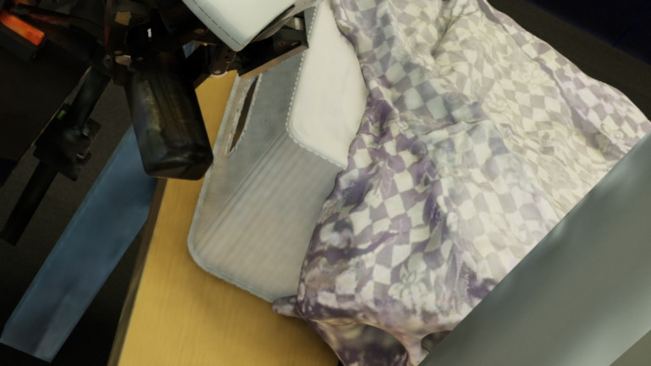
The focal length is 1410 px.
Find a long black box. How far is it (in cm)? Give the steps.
Pixel: (164, 120)
Endpoints: (134, 129), (200, 110)
Apparent size = √((200 − 134)² + (129 − 110)²) = 69 px
Actual size ≈ 4.7 cm
Distance = focal length × actual size ÷ apparent size = 1410 × 4.7 ÷ 69 = 96.0 cm
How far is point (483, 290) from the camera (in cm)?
106.1
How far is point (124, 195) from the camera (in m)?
1.704
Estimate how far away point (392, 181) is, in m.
1.074
